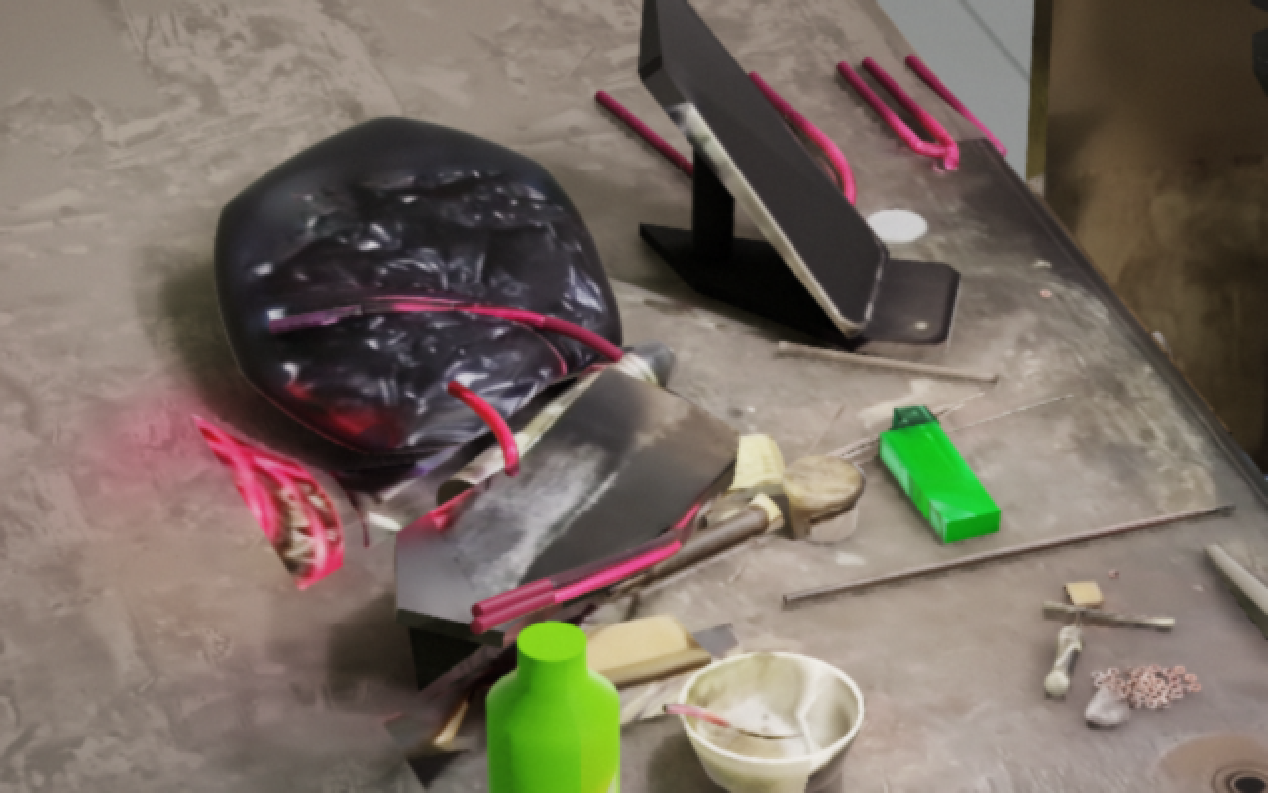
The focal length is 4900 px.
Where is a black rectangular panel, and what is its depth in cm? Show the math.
Location: (706, 92)
Edge pixels: (685, 283), (812, 156)
Size in pixels = √((812 - 685)² + (283 - 156)²) = 180 px
True size ≈ 7.5 cm
Depth = focal length · true size / size in pixels = 4900 · 7.5 / 180 = 204.2 cm
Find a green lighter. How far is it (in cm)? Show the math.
Location: (942, 478)
Edge pixels: (909, 497), (962, 458)
Size in pixels = √((962 - 909)² + (497 - 458)²) = 66 px
True size ≈ 2.7 cm
Depth = focal length · true size / size in pixels = 4900 · 2.7 / 66 = 200.5 cm
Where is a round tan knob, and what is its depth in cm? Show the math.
Location: (817, 512)
Edge pixels: (823, 455), (823, 542)
Size in pixels = 542 - 455 = 87 px
True size ≈ 3.4 cm
Depth = focal length · true size / size in pixels = 4900 · 3.4 / 87 = 191.5 cm
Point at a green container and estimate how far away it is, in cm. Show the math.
Location: (535, 708)
Edge pixels: (487, 707), (620, 707)
Size in pixels = 620 - 487 = 133 px
True size ≈ 4.5 cm
Depth = focal length · true size / size in pixels = 4900 · 4.5 / 133 = 165.8 cm
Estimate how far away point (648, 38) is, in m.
1.987
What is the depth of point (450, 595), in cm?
178.7
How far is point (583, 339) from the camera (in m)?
1.957
